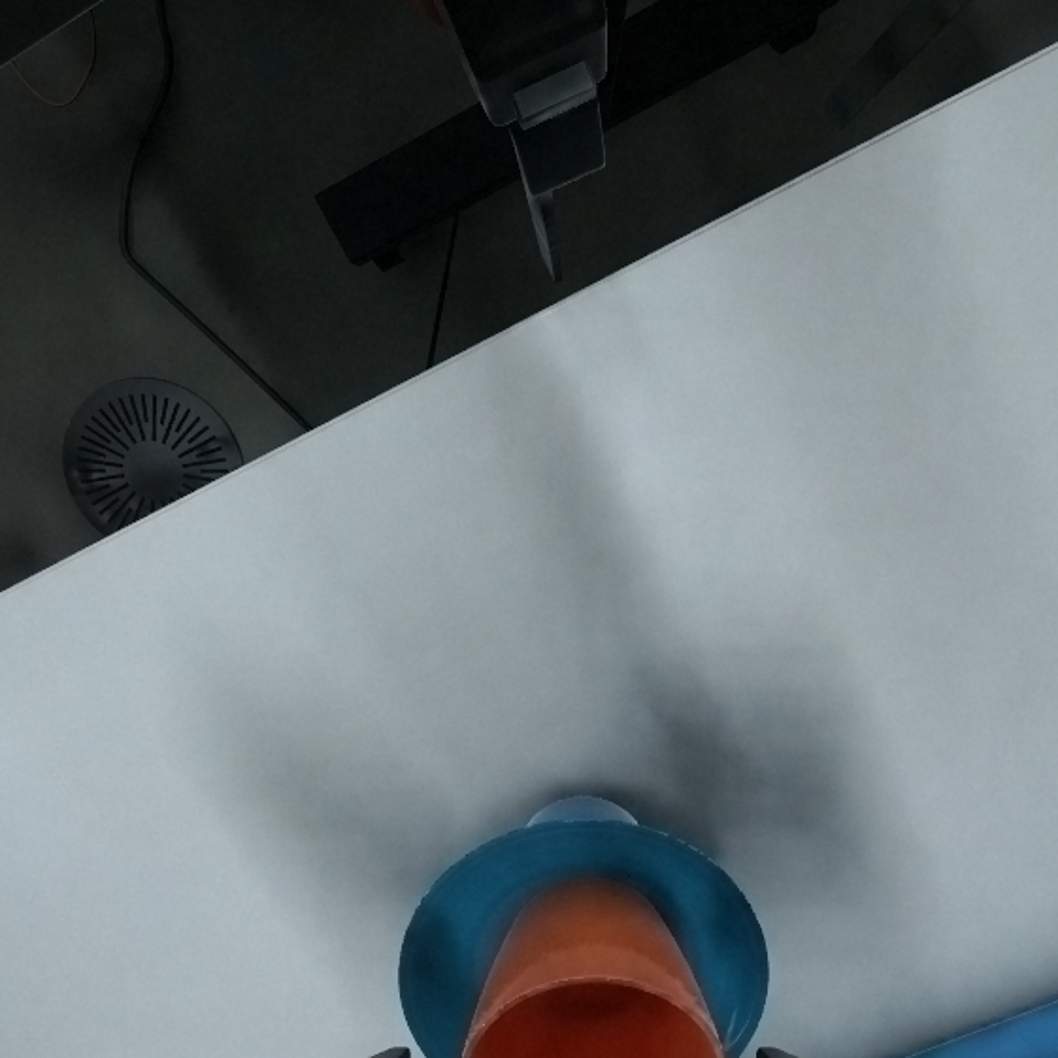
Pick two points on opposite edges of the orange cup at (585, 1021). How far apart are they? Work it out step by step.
Actual span: about 5.1 cm
Edges: (471, 1021), (712, 1021)
Apparent span = 712 - 471 = 241 px
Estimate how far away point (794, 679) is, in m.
0.218
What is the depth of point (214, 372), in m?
0.825
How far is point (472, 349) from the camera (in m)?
0.194
